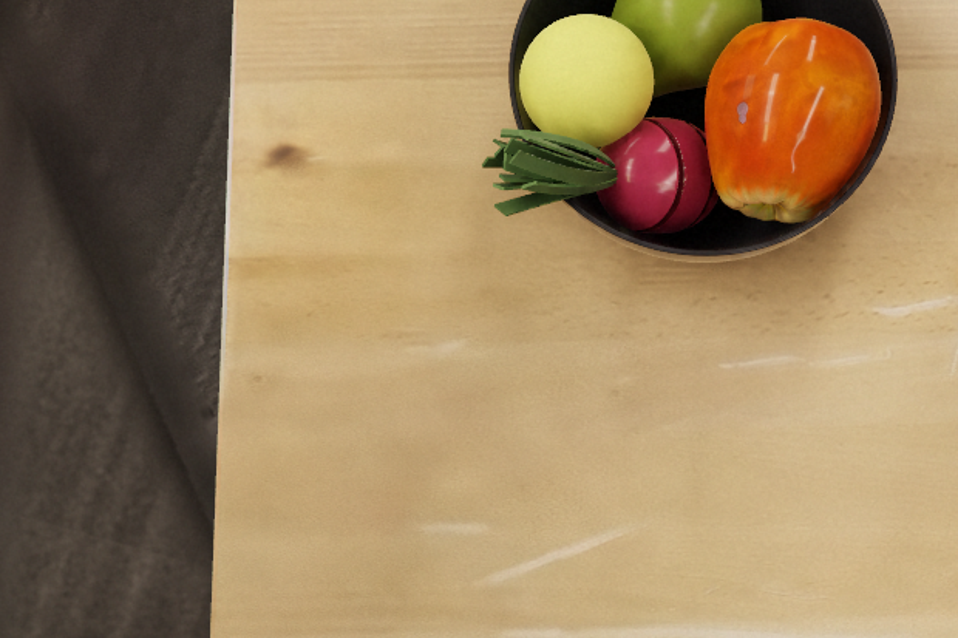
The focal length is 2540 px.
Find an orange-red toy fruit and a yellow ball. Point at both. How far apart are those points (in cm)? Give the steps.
Orange-red toy fruit: at (798, 156), depth ≈ 108.2 cm
Yellow ball: at (587, 99), depth ≈ 108.6 cm
Offset across the image ≈ 9.3 cm
Depth offset = 108.6 - 108.2 = 0.4 cm
Total distance = sqrt(offset across the image^2 + depth offset^2) = sqrt(9.3^2 + 0.4^2) = 9.3 cm
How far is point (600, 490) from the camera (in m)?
1.107
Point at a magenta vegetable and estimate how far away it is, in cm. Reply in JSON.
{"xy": [626, 172], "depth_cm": 109.9}
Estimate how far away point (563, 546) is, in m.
1.097
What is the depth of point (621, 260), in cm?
114.7
